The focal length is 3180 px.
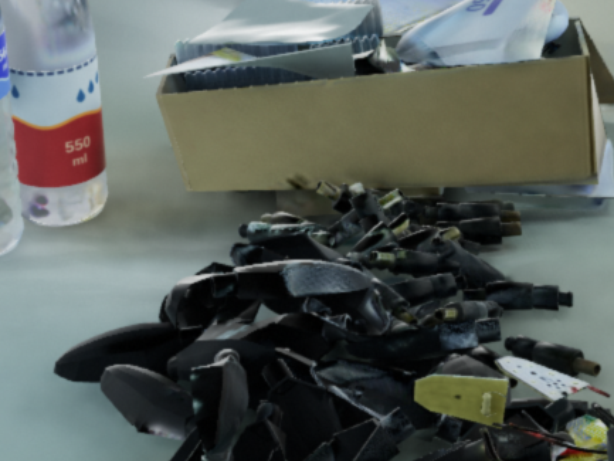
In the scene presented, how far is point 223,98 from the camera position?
215.5 cm

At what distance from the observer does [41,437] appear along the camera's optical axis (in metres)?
1.942

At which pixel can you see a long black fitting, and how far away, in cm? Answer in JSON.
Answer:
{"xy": [448, 339], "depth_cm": 191.5}

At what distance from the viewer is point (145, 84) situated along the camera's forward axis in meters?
2.432

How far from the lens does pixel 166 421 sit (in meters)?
1.920

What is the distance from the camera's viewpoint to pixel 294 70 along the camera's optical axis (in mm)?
2193

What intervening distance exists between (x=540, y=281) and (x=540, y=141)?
118 mm

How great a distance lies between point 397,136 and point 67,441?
36.1 cm

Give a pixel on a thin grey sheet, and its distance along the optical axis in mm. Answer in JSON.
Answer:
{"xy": [295, 16], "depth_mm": 2244}

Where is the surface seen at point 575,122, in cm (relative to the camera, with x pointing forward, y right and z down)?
(216.0, 18.3, -7.3)

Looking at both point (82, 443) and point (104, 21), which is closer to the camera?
point (82, 443)

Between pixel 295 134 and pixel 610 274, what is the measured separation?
0.237 metres

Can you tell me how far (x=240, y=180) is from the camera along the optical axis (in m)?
2.166

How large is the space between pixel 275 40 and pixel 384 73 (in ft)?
0.272

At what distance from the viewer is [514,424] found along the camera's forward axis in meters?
1.771

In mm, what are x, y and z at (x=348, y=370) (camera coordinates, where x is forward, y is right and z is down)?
(1898, 25, 84)

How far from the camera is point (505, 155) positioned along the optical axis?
2166mm

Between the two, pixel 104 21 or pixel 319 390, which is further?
pixel 104 21
